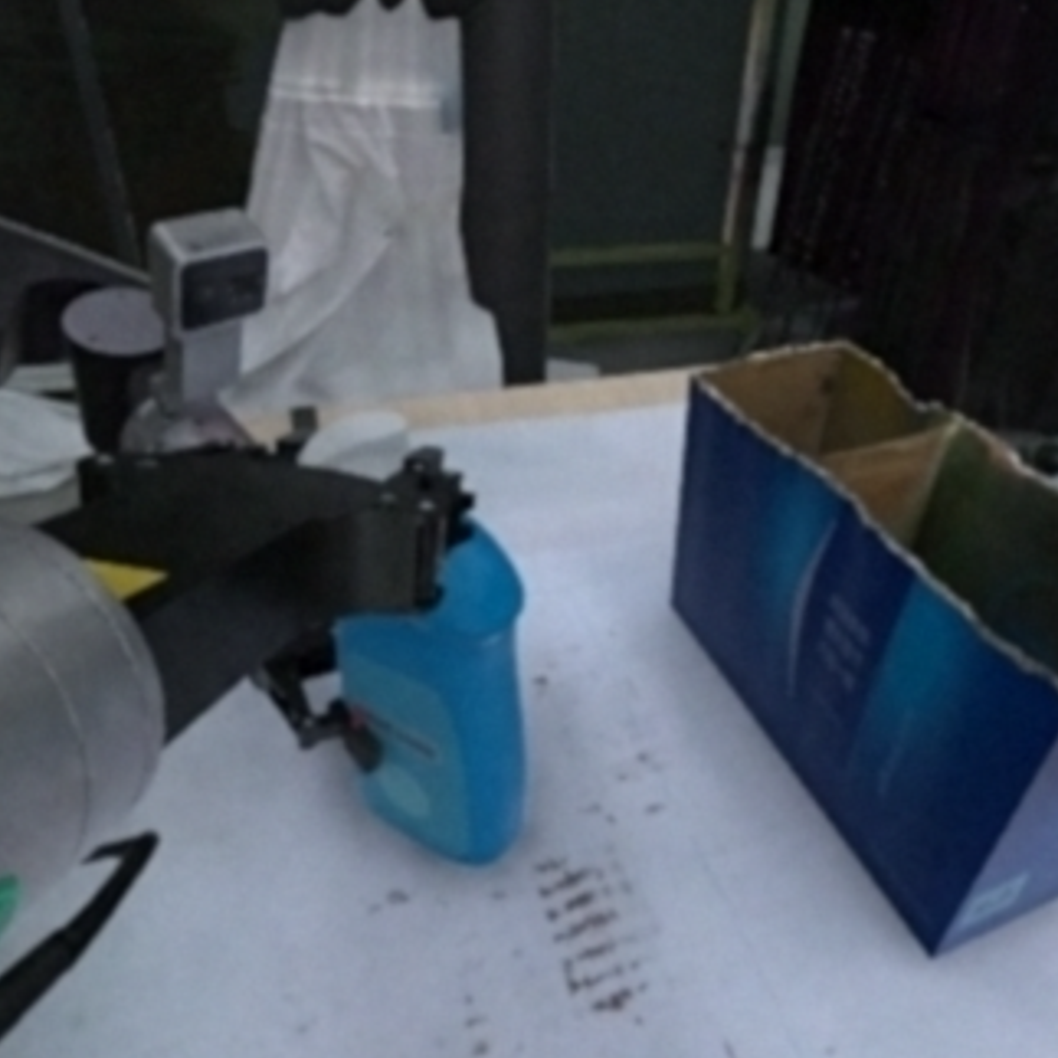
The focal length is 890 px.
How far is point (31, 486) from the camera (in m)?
1.745
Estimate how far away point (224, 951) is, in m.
0.365
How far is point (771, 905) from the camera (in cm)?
39.5
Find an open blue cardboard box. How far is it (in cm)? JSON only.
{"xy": [1007, 650], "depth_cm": 30.5}
